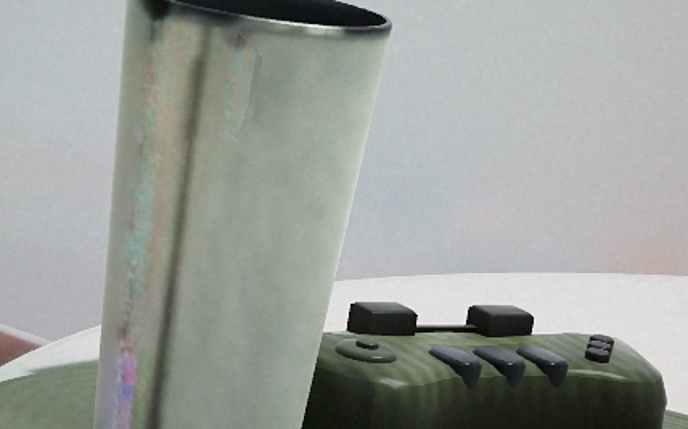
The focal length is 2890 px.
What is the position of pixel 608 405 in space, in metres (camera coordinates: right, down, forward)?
(0.093, 0.068, 1.020)

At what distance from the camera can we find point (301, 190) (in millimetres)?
874

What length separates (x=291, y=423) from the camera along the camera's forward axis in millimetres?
904

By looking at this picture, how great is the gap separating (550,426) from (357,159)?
6.62 inches

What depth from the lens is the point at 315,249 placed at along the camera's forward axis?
0.885 meters

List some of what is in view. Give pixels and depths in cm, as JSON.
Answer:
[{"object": "tall white cylinder", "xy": [222, 415], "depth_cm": 88.6}, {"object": "camouflage game controller", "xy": [500, 371], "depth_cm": 100.2}]

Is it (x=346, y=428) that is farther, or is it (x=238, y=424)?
(x=346, y=428)

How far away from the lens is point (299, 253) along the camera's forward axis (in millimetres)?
881

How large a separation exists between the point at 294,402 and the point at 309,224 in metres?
0.060

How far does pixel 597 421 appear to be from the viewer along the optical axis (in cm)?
102.1

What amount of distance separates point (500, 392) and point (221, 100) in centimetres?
19.2

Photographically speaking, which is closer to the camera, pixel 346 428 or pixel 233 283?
pixel 233 283

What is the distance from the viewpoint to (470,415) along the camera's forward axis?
0.995 metres

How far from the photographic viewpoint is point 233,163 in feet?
2.839

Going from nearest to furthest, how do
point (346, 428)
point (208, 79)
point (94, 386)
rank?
point (208, 79)
point (346, 428)
point (94, 386)

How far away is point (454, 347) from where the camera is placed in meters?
1.014

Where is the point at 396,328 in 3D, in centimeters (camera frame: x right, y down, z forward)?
(1.8, 4.0, 102.3)

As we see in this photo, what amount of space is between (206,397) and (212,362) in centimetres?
1.2
